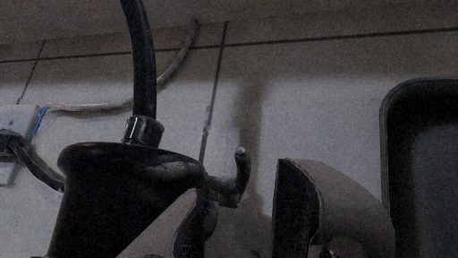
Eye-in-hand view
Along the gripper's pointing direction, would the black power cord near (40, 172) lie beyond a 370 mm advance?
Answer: Nope.
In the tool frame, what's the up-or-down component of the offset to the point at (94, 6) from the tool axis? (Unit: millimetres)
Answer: Up: 84 mm.
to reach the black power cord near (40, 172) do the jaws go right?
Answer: Nope.
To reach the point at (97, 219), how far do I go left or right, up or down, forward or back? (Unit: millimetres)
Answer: Left: 72 mm, down: 29 mm, forward: 22 mm.
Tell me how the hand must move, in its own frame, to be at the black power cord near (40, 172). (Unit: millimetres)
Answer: Left: 219 mm, down: 94 mm, forward: 180 mm.
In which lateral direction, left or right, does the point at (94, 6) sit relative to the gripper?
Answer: Left.
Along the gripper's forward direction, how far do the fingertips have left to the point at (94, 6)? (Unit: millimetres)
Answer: 292 mm.
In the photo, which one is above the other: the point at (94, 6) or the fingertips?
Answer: The point at (94, 6).
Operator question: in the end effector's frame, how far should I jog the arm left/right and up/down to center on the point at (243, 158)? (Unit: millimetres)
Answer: Right: 6 mm, down: 10 mm.
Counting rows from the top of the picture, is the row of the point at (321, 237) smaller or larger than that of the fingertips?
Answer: Larger.
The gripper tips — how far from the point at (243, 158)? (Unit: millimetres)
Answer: 56 mm.
